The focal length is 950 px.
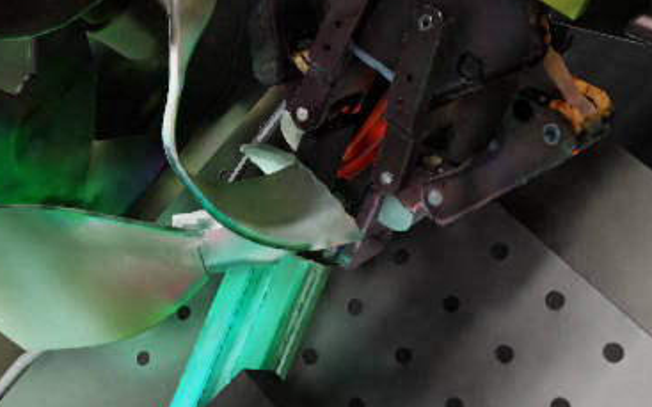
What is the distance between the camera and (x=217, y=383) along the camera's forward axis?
1.112 feet

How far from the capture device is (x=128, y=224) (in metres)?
0.31

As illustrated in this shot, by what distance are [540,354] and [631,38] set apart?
0.19 metres

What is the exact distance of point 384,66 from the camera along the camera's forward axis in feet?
0.96

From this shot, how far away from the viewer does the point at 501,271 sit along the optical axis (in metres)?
0.34

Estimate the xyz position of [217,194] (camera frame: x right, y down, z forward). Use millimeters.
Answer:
(-27, -2, 232)

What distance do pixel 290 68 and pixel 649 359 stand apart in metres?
0.15

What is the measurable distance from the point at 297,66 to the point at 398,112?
51mm

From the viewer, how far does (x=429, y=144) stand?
0.32 meters

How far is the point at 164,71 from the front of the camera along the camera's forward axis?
0.42 m

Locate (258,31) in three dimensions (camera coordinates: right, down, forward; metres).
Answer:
(-0.023, -0.058, 0.317)

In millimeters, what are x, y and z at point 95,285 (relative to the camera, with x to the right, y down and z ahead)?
(-85, 30, 344)

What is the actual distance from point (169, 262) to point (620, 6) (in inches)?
8.41

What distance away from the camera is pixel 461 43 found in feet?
0.89

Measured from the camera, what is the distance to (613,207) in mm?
341

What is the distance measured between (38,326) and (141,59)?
5.25 inches

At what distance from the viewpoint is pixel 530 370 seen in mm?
325
